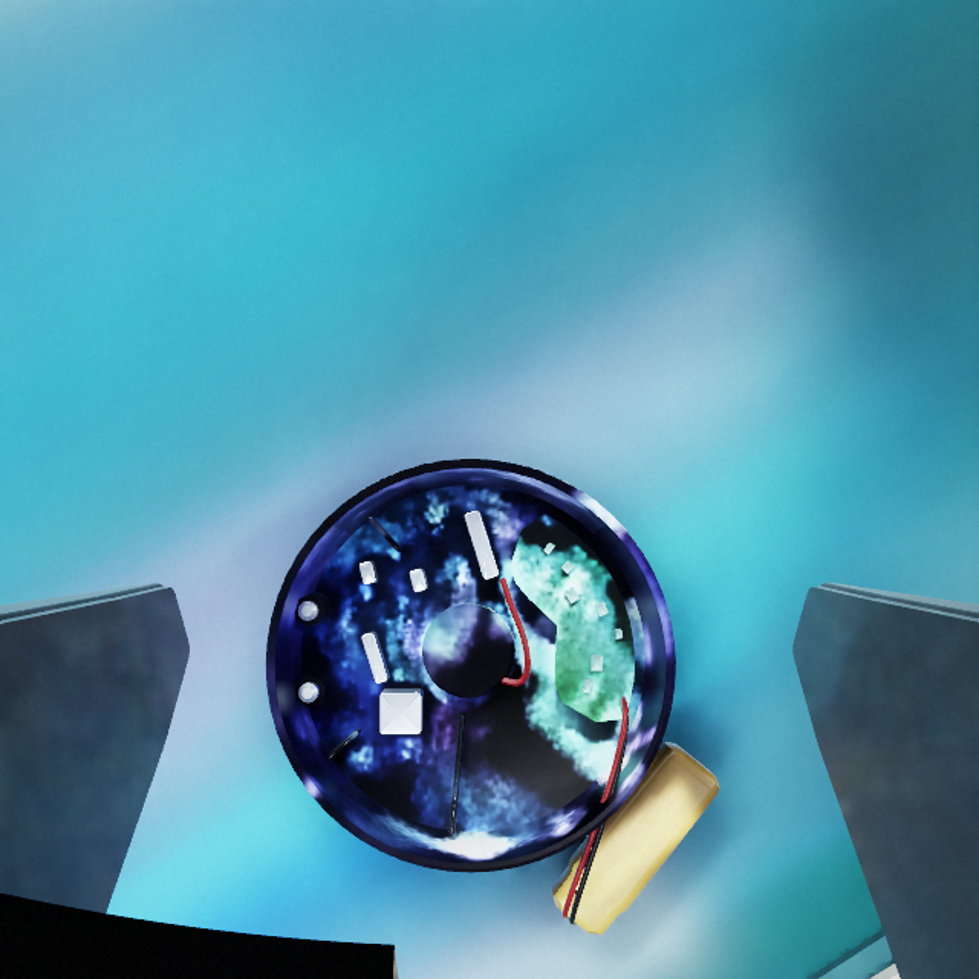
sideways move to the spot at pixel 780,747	0.044 m right
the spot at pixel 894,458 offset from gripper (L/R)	0.062 m right
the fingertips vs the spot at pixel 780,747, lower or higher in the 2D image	higher
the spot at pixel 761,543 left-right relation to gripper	right
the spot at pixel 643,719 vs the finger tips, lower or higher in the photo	lower
